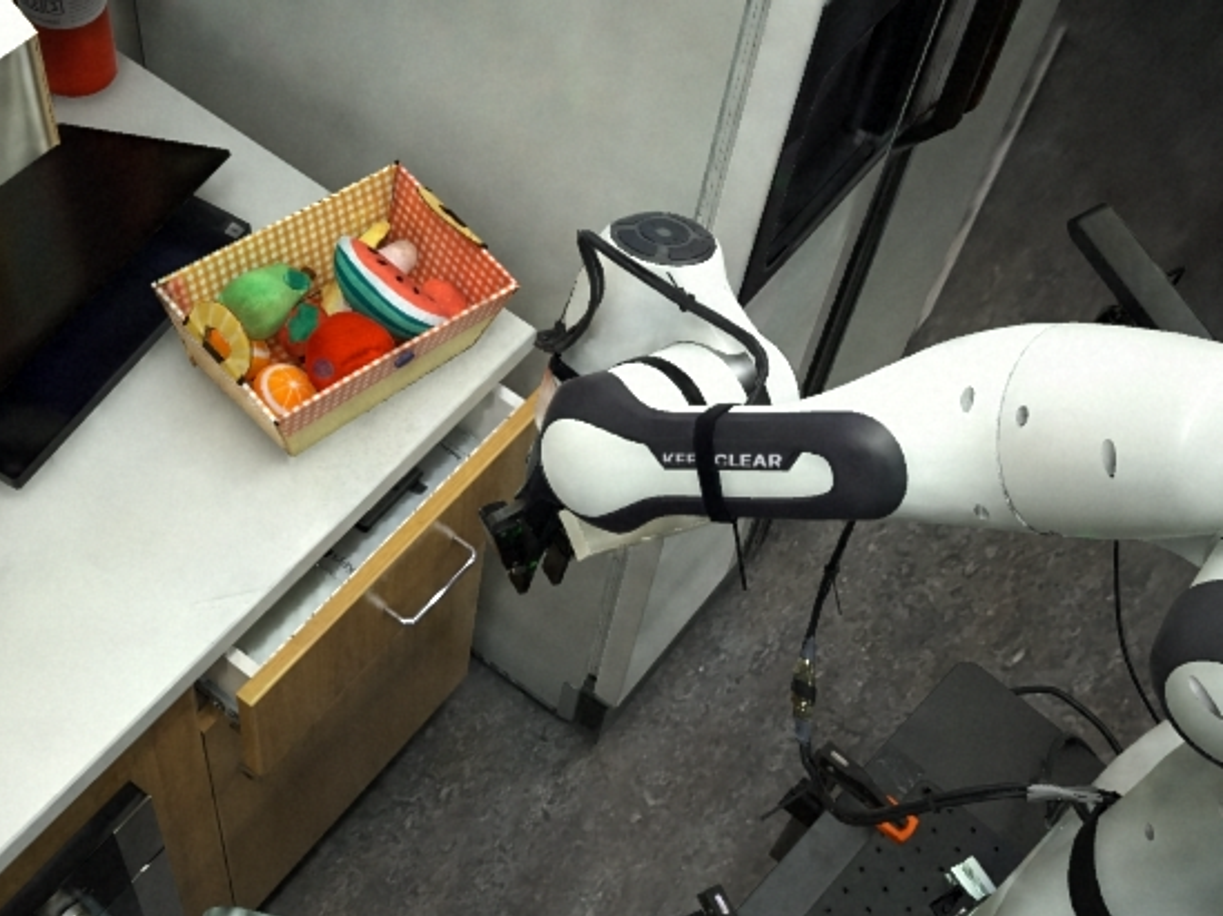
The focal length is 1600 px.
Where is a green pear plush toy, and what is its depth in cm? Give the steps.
Pixel: (261, 290)
Opposite edges: (251, 269), (289, 312)
Apparent size = sqrt((289 - 251)**2 + (312 - 269)**2) = 57 px
Actual size ~ 5.0 cm
Distance from the camera = focal length * actual size / apparent size = 1600 * 5.0 / 57 = 140.4 cm
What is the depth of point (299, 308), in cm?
144.3
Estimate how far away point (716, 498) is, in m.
0.90
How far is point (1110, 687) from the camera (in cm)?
239.1
